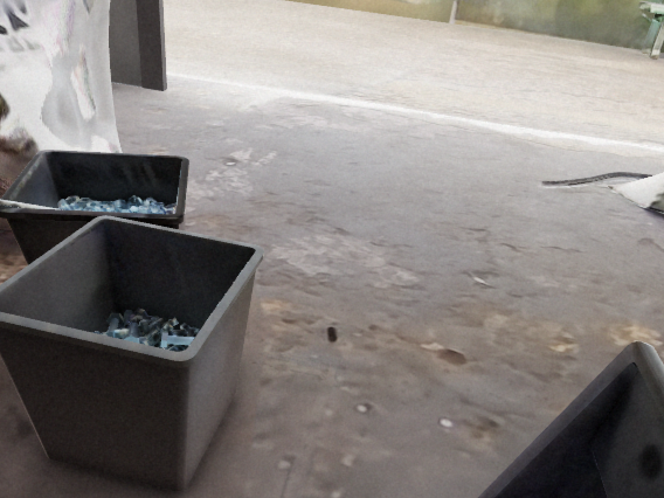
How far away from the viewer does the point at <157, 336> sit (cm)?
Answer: 39.0
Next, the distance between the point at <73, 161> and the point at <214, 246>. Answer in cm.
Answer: 19.4
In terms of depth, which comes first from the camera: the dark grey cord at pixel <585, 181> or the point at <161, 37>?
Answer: dark grey cord at pixel <585, 181>
